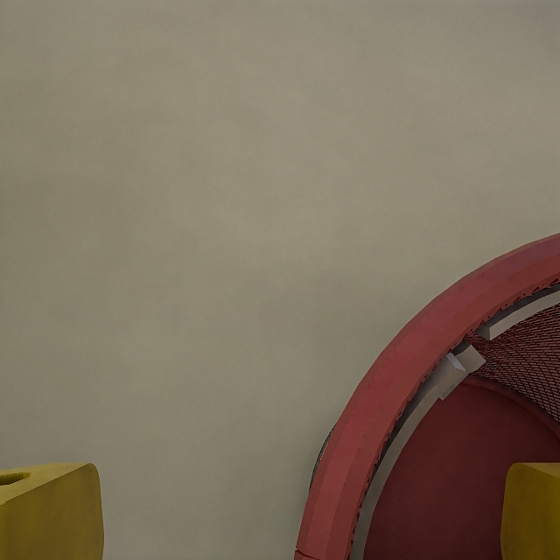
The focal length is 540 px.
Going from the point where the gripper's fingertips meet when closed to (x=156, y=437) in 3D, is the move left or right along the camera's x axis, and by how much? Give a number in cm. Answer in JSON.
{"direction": "left", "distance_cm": 3.8}

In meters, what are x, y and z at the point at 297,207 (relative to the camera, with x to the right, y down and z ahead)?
(0.006, -0.023, 0.170)

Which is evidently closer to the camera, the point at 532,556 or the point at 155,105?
the point at 532,556

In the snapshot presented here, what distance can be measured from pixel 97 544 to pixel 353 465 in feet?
0.121

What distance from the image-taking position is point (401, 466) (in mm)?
146

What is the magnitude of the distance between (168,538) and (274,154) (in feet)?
0.389

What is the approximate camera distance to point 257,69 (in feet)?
0.607

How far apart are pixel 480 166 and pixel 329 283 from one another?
2.52 inches

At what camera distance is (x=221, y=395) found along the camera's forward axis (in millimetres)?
154

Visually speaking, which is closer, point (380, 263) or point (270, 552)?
point (270, 552)

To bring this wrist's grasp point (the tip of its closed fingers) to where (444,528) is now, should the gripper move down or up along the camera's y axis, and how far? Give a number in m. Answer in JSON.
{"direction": "down", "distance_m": 0.036}

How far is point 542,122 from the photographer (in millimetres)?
179

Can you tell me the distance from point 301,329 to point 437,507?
0.061 meters

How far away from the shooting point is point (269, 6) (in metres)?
0.193

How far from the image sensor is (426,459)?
0.481 feet

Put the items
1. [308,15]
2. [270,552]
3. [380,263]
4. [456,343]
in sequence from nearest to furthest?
[456,343] < [270,552] < [380,263] < [308,15]

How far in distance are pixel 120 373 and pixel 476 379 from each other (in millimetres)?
102

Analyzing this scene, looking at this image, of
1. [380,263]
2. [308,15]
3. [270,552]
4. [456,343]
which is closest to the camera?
[456,343]

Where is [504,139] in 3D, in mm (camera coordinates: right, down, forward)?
(74, -46, 177)

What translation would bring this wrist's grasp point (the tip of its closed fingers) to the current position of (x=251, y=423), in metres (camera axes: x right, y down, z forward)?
(-0.011, 0.011, 0.082)

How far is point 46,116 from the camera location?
7.09 inches

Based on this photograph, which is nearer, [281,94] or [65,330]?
[65,330]

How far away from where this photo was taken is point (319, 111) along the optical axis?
18.0 cm

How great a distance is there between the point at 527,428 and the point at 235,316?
3.47 inches

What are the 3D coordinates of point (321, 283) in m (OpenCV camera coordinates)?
(0.013, 0.001, 0.163)

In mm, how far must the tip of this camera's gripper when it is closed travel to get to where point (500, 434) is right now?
99

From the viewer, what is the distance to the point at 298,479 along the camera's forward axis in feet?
0.483
